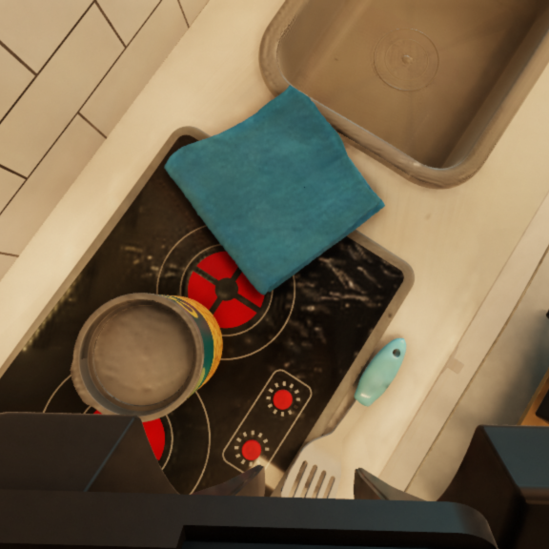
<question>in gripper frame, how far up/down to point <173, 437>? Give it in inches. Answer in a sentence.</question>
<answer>The up/down move of the end effector in its own frame that lines it up with point <173, 437> is 2.6 inches down.</answer>
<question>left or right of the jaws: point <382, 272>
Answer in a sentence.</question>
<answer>For point <382, 272>, it's right.</answer>
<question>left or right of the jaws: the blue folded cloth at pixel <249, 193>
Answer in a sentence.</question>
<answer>For the blue folded cloth, it's left.</answer>
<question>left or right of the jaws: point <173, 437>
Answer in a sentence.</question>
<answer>For point <173, 437>, it's left.</answer>
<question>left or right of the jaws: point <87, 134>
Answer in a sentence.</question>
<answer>For point <87, 134>, it's left.</answer>
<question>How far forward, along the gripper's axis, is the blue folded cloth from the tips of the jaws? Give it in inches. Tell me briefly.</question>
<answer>Estimated 6.0 inches.</answer>
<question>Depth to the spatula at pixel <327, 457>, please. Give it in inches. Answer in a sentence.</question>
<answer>I'd say 9.9 inches.</answer>
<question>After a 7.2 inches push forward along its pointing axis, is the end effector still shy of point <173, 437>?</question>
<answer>no</answer>
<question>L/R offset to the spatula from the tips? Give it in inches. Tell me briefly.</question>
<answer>Should be 0.4 inches to the right.</answer>
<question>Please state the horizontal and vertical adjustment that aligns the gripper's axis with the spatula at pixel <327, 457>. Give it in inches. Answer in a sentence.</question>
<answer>Shift 0.4 inches to the right and 3.1 inches down.</answer>
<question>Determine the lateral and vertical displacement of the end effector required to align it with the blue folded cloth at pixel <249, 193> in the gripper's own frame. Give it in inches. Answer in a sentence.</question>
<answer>In the gripper frame, pointing the fingers straight at the blue folded cloth at pixel <249, 193> calls for a shift of 1.7 inches to the left and 2.9 inches up.</answer>
